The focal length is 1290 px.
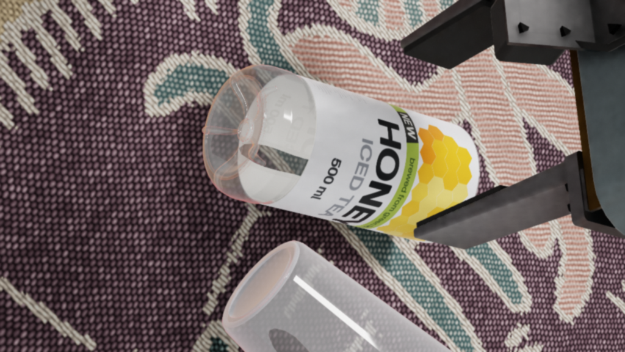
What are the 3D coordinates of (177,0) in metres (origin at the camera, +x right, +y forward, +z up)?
(-0.059, 0.569, 0.077)

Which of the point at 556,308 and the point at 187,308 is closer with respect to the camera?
the point at 187,308

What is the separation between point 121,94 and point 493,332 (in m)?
0.232

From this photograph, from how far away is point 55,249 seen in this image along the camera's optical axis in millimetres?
512

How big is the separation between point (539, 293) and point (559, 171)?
0.209 meters

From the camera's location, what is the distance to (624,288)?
0.722 meters

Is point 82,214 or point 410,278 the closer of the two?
point 82,214

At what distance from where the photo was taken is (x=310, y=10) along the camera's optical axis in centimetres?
61.5

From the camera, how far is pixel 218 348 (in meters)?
0.549

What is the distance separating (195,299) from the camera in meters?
0.548

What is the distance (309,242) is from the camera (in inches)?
23.19

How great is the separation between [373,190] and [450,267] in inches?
4.17

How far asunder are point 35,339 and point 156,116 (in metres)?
0.111

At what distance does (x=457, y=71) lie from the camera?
67.0 centimetres

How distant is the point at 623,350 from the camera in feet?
2.329

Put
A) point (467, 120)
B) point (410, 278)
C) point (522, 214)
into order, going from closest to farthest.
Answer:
1. point (522, 214)
2. point (410, 278)
3. point (467, 120)

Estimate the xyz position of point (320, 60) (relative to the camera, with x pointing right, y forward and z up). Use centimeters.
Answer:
(0.4, 61.5, 5.5)

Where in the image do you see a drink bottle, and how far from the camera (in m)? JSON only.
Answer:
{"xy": [380, 158], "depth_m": 0.550}
